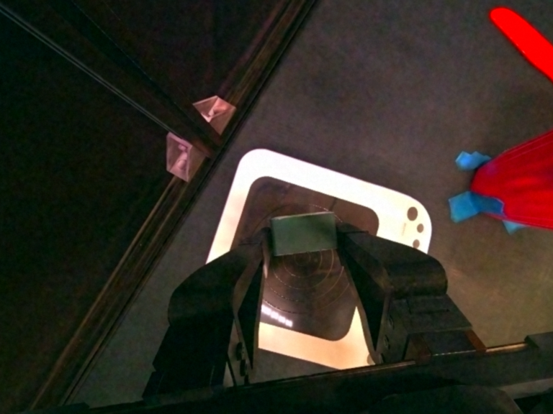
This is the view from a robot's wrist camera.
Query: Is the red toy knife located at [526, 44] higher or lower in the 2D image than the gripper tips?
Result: higher
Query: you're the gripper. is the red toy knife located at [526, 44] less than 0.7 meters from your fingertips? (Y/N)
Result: Y
